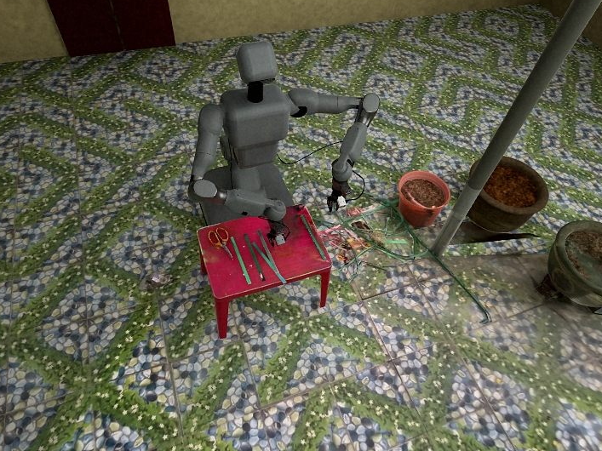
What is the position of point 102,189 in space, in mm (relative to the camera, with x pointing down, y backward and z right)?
(-263, -2981, -1429)

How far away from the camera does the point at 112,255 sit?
8.743 ft

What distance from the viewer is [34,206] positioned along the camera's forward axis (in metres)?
2.849

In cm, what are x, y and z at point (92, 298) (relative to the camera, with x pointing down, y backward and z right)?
(43.4, -248.4, -124.7)

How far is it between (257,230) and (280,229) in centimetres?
35.0

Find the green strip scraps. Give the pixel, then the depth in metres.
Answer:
(415, 242), 2.879 metres

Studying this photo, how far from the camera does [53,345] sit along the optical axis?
90.68 inches

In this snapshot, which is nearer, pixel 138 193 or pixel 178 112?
pixel 138 193

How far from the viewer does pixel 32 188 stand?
9.643ft

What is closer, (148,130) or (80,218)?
(80,218)

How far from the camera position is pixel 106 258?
265.0 centimetres

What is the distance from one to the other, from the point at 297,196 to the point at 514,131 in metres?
1.559

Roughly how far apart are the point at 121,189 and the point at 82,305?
0.915 metres

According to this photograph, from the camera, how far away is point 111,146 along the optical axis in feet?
10.627

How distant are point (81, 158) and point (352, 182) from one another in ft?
6.835

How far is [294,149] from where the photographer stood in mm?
3375

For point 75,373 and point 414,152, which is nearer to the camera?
point 75,373

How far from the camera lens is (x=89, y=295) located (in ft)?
8.177
